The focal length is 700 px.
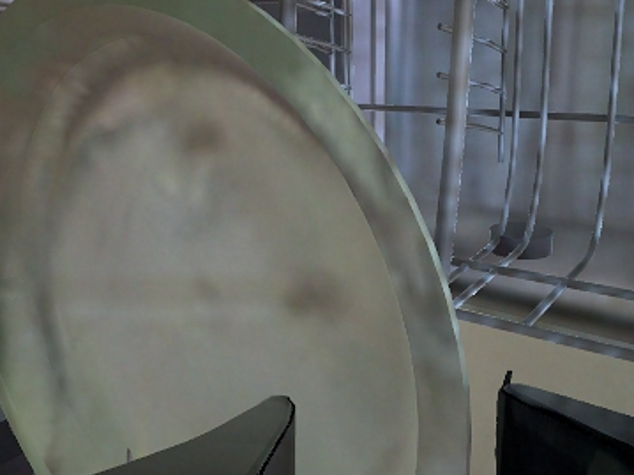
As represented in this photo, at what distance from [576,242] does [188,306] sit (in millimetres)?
337

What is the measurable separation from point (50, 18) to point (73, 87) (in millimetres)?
22

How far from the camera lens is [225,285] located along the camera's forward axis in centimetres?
12.9

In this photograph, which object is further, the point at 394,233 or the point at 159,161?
the point at 159,161

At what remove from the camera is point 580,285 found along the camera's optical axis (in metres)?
0.331

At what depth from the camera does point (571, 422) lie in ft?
0.238

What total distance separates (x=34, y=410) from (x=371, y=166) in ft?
0.400

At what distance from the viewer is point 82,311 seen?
0.534ft

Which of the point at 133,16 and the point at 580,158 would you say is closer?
the point at 133,16

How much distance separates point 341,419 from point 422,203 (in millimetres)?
383

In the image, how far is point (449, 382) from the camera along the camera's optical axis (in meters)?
0.087

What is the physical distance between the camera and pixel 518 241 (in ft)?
1.270

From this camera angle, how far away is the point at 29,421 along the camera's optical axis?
0.549 feet

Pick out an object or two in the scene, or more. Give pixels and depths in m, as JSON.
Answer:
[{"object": "dish rack", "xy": [539, 237], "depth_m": 0.389}]

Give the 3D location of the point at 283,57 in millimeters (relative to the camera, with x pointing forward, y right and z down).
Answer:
(90, -4, -24)

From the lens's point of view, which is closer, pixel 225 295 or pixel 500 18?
pixel 225 295

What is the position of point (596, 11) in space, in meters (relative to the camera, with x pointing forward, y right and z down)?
(0.391, 0.159, -0.129)

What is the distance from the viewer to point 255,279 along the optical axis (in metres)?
0.124
